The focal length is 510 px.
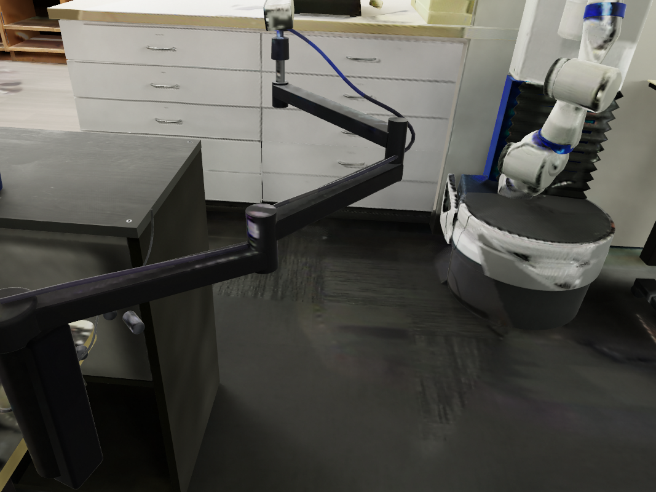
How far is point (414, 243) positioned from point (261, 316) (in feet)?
2.73

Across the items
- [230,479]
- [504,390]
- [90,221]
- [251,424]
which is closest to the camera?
[90,221]

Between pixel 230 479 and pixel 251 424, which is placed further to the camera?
pixel 251 424

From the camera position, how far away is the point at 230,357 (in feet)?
5.32

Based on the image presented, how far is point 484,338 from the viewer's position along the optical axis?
1780 mm

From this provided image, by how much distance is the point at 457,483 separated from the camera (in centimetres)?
130.5

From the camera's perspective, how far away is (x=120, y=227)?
0.80 metres

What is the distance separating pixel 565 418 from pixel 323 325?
0.79m

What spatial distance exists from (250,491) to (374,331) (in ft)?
2.31

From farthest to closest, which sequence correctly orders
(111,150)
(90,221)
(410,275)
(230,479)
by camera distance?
(410,275) → (230,479) → (111,150) → (90,221)

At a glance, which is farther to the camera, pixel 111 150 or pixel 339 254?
pixel 339 254

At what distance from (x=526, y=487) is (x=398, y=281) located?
2.923 feet

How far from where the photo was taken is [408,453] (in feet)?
4.49

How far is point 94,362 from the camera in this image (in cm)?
96.5

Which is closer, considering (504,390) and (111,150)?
(111,150)

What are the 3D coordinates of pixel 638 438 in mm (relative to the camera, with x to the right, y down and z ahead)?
(865, 538, 1465)

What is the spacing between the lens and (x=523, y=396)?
5.140ft

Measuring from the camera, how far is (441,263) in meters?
2.17

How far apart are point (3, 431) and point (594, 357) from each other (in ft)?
5.72

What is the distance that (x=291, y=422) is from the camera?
56.20 inches

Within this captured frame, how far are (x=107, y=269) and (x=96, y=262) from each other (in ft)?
0.07

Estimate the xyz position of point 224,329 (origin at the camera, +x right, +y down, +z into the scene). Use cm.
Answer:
(-35.2, 28.4, 173.2)

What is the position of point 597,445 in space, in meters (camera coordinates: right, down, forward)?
(0.737, 0.547, 1.435)
